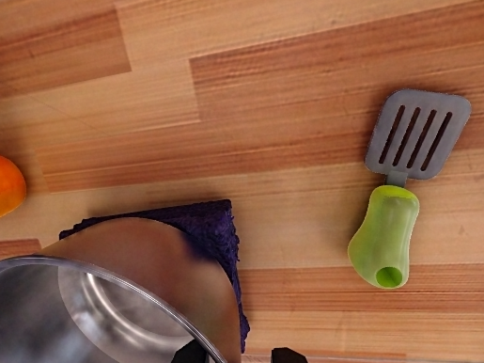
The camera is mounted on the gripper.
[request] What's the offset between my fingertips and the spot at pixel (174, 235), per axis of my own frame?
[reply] left by 1.1 inches; up by 1.6 inches; forward by 0.8 inches
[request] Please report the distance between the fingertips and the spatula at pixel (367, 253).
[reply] 2.7 inches
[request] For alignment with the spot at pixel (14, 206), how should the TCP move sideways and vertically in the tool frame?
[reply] left by 5.3 inches; up by 1.2 inches
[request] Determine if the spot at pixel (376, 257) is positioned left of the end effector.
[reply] no
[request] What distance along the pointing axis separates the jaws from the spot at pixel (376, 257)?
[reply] 0.7 inches
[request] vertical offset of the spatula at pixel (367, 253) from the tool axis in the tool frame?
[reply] up by 1.2 inches
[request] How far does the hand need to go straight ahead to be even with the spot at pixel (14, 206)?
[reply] 2.4 inches
